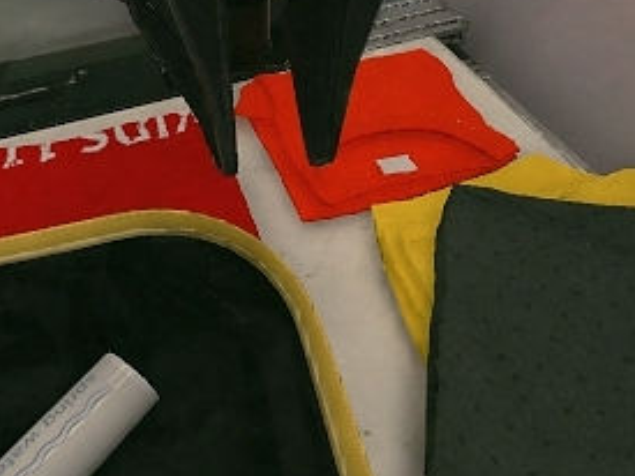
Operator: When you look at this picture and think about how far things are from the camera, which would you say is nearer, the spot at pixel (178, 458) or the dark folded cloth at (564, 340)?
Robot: spot at pixel (178, 458)
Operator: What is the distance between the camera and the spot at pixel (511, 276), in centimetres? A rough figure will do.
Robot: 35
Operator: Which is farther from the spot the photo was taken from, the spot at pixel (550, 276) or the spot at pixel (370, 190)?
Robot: spot at pixel (370, 190)
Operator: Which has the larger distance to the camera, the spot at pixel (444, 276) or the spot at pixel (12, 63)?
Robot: spot at pixel (12, 63)
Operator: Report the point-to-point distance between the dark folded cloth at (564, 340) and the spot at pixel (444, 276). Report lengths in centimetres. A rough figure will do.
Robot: 9
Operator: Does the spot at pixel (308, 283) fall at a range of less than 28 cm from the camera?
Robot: No
